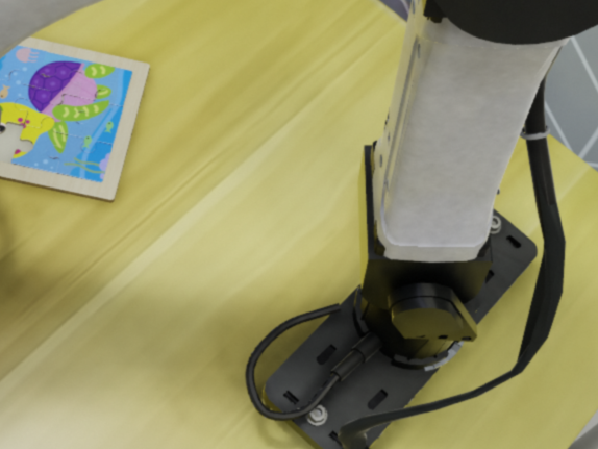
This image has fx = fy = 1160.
The vector from the surface at (274, 348) to the sea turtle puzzle board seen at (3, 144) has a length of 22 centimetres.
The z-distance from the camera to the sea turtle puzzle board seen at (3, 144) is 75 centimetres.
The distance from the camera to the surface at (125, 163) is 76 centimetres.
The range from the camera to the surface at (562, 397) is 73 centimetres.
In camera coordinates, the surface at (449, 196) has a depth of 53 centimetres.
distance from the surface at (562, 397) to the surface at (377, 438) is roughly 14 centimetres
The camera depth at the surface at (377, 438) is 67 centimetres.
Of the surface at (274, 348) and the surface at (385, 63), the more remote from the camera is the surface at (385, 63).
